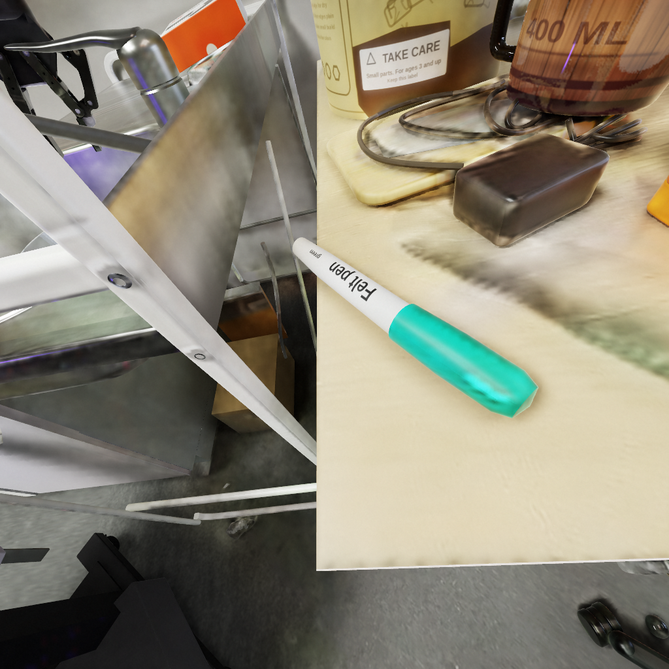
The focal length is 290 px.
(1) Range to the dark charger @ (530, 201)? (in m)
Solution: 0.125 meters
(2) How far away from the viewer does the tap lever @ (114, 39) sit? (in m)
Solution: 0.238 meters
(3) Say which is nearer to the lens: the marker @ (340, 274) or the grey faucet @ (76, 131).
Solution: The marker
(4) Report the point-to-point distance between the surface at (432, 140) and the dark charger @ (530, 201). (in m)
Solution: 0.116 meters
